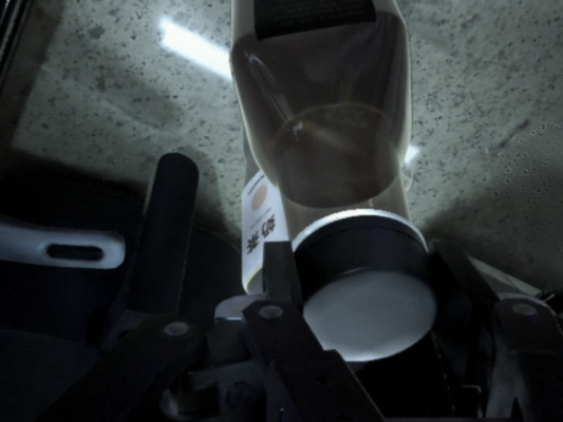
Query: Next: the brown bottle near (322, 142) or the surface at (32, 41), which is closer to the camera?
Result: The brown bottle near (322, 142) is closer.
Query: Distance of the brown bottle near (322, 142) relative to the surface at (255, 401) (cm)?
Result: Best guess: 8.6 centimeters.
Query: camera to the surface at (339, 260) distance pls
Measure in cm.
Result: Roughly 15.0 centimeters from the viewpoint.
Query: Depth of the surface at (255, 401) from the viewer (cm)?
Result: I'd estimate 12.3 centimeters.
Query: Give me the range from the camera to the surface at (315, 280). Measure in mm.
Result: I'd say 151 millimeters.
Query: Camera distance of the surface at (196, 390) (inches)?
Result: Around 4.7 inches.
